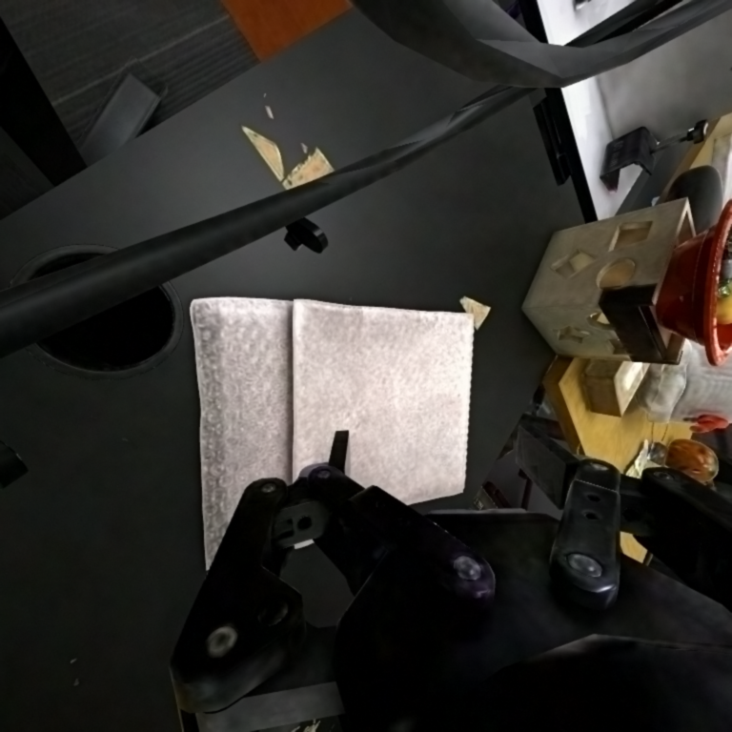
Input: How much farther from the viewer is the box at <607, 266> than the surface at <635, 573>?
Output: ~0.293 m.
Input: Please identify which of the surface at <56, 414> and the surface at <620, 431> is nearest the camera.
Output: The surface at <56, 414>.
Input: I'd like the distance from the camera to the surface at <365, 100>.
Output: ~0.266 m.
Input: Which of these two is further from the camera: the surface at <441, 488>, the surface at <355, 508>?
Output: The surface at <441, 488>.
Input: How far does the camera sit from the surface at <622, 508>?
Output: ~0.102 m.
